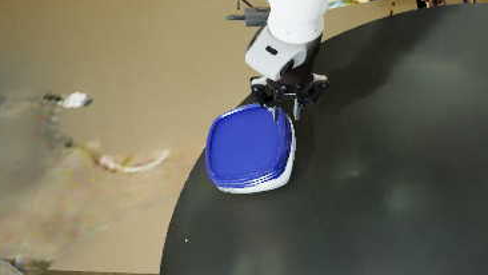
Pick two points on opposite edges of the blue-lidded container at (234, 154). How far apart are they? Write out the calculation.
True size ≈ 18.1 cm
Edge pixels: (205, 145), (291, 145)
Size in the image = 291 - 205 = 86 px
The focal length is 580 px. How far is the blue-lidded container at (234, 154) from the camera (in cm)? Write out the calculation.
Distance = focal length * true size / size in the image = 580 * 18.1 / 86 = 122.1 cm
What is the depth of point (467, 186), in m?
1.034
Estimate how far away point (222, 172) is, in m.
1.155
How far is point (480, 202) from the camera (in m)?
1.011
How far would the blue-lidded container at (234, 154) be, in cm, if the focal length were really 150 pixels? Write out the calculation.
Distance = focal length * true size / size in the image = 150 * 18.1 / 86 = 31.6 cm
